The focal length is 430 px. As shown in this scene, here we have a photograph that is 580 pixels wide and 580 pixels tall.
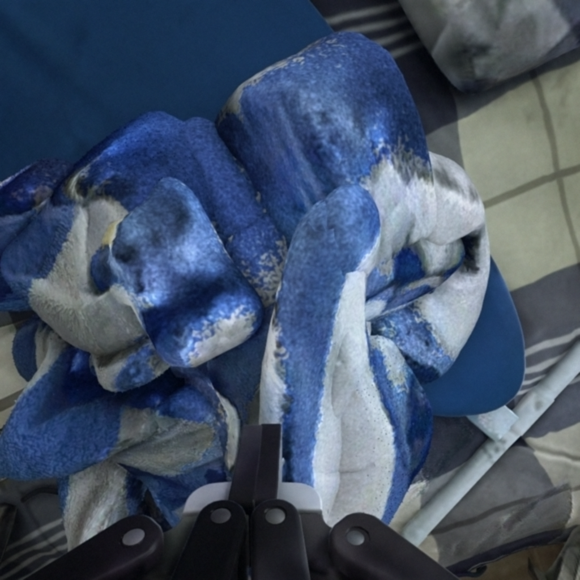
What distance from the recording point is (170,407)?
288mm

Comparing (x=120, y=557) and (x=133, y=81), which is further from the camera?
(x=133, y=81)

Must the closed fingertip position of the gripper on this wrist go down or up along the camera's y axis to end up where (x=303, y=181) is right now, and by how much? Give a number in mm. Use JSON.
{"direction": "up", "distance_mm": 116}

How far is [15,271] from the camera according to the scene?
0.888ft

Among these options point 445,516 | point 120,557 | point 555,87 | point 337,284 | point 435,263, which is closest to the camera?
point 120,557

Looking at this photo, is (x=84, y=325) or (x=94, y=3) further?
(x=94, y=3)

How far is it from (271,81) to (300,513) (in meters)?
0.221

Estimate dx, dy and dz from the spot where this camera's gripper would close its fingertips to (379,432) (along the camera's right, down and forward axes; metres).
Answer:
(0.065, 0.034, 0.120)

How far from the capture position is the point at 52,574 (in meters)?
0.086

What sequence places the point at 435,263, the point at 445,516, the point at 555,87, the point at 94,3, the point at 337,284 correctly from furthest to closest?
the point at 445,516
the point at 555,87
the point at 94,3
the point at 435,263
the point at 337,284

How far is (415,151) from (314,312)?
0.403ft

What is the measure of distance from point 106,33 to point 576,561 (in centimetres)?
70.8

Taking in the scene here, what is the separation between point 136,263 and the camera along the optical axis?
0.764 feet

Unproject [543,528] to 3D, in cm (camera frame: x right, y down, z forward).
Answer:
(27.9, 26.3, 47.4)

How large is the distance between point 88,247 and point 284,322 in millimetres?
126

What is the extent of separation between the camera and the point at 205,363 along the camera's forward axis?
29.2cm

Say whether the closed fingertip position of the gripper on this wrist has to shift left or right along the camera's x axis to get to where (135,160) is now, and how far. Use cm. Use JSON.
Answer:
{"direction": "left", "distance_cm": 8.3}

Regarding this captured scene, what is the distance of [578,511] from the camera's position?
1.507 ft

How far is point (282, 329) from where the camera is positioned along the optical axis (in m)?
0.217

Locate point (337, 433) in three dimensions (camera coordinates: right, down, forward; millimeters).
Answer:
(28, 86, 258)

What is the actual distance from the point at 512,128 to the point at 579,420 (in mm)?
295

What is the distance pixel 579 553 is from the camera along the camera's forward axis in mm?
480

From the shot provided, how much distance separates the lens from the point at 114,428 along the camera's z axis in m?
0.276

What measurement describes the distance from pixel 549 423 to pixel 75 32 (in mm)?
557

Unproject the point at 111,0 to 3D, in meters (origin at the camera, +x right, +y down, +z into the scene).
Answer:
(-0.142, -0.231, 0.344)

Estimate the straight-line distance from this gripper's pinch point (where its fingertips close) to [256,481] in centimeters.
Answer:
3.1

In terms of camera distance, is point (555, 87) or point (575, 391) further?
point (575, 391)
